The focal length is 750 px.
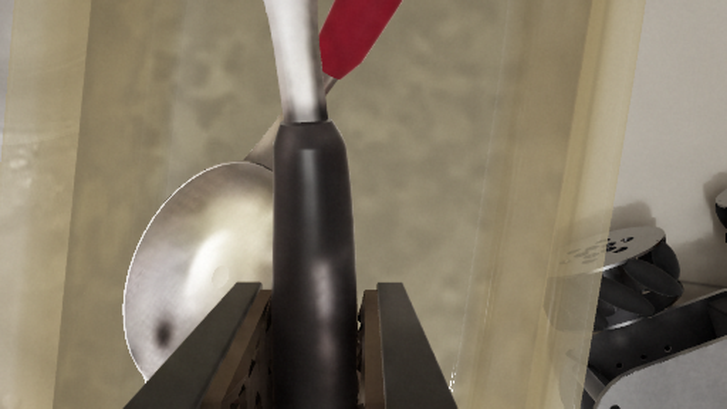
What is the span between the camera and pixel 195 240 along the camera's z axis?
0.587 ft

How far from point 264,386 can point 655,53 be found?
1078 millimetres

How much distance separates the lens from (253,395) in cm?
9.2

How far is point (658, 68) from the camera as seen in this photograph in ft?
3.497

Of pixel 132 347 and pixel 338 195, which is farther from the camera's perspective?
pixel 132 347

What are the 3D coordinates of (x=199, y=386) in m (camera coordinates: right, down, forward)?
(-0.017, 0.019, 0.076)

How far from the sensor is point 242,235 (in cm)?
17.9

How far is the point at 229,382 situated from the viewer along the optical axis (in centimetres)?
7.9

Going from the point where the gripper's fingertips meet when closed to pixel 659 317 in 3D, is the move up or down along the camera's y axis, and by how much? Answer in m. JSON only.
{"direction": "down", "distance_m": 0.117}

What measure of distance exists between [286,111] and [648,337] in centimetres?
94.0

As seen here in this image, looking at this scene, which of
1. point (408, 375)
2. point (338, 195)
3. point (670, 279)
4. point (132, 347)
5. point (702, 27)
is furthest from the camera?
point (702, 27)

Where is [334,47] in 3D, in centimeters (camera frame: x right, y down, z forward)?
(-0.6, -3.2, 15.5)

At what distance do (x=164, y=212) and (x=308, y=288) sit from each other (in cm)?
7.9

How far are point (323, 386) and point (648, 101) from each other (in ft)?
3.481

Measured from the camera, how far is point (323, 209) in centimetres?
10.0

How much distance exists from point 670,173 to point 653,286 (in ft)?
0.785

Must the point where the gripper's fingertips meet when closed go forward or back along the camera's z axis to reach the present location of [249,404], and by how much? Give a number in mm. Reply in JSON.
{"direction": "back", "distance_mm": 29}

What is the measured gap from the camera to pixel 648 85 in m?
1.068

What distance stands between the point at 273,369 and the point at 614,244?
3.075 ft

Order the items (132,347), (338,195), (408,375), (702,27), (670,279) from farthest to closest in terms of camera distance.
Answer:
1. (702,27)
2. (670,279)
3. (132,347)
4. (338,195)
5. (408,375)

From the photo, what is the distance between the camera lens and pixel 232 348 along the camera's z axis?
9.0 cm

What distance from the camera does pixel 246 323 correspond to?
0.099 m

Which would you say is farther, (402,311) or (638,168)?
(638,168)

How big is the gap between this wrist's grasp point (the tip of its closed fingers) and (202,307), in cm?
7.0

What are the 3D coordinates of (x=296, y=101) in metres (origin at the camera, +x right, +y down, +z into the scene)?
(-0.009, -0.014, 0.099)

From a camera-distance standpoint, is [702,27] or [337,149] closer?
[337,149]

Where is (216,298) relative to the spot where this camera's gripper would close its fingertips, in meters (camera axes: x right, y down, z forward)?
(-0.029, -0.002, 0.062)
